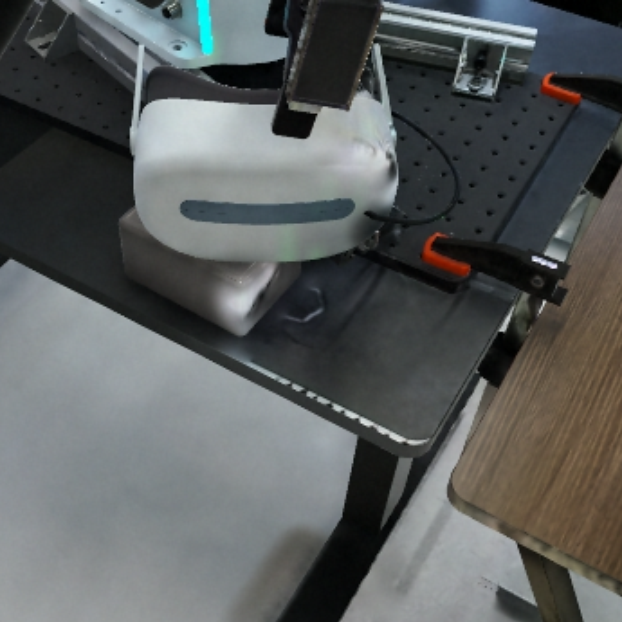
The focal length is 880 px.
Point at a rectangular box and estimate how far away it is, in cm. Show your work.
Position in the image: (219, 298)
Edges: (122, 249), (275, 301)
Apparent span = √((275 − 122)² + (301 − 249)²) = 162 px
Physical span ≈ 11.8 cm
Depth = focal length × physical span ÷ apparent span = 880 × 11.8 ÷ 162 = 64.1 cm
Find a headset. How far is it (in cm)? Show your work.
Position in the image: (262, 179)
Edges: (131, 154), (394, 152)
Apparent span = √((394 − 131)² + (154 − 152)²) = 263 px
Physical span ≈ 16.4 cm
Depth = focal length × physical span ÷ apparent span = 880 × 16.4 ÷ 263 = 54.9 cm
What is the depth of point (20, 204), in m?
0.727
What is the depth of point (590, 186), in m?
0.862
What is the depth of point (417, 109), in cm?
80.6
